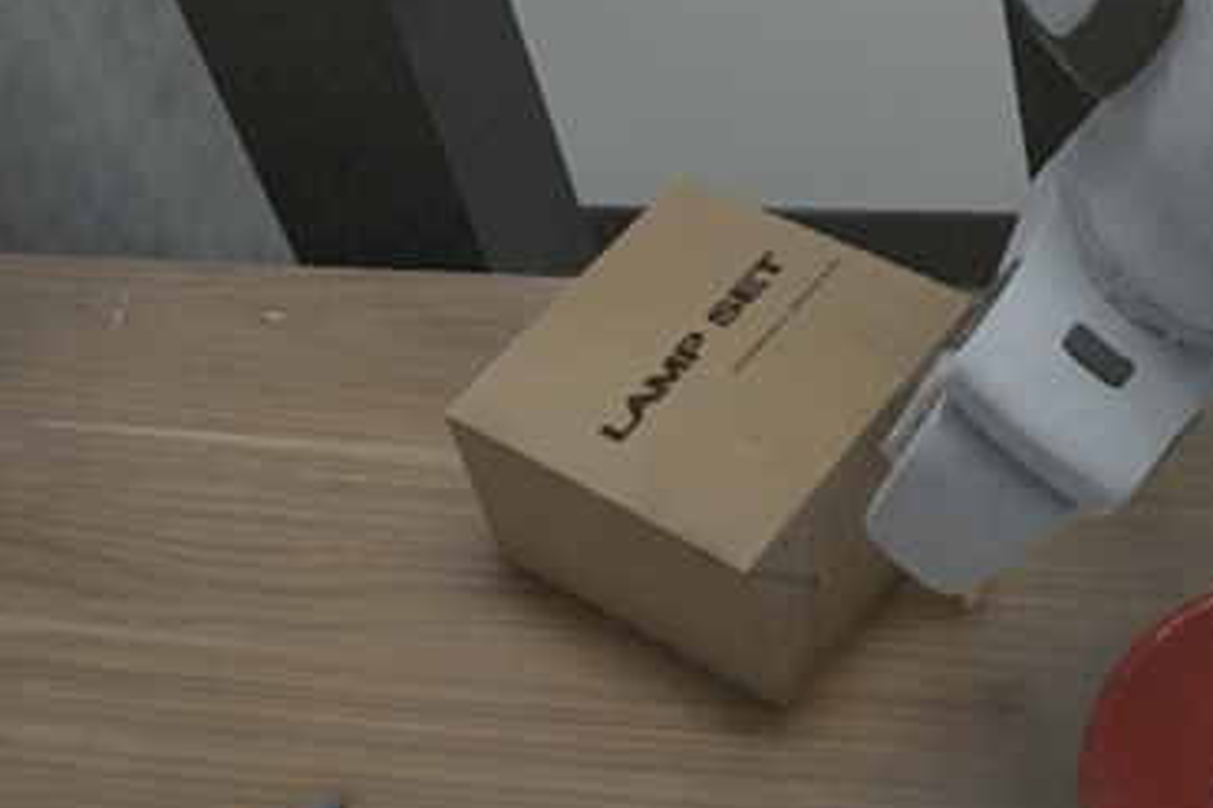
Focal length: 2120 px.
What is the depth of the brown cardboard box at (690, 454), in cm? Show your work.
Physical span ≈ 17.0 cm
Edges: (606, 609), (814, 231)
Span in pixels = √((814 - 606)² + (609 - 231)²) = 431 px
Distance = focal length · physical span / span in pixels = 2120 · 17.0 / 431 = 83.6 cm
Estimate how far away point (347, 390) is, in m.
0.970
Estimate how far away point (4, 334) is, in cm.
105.0
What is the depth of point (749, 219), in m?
0.871
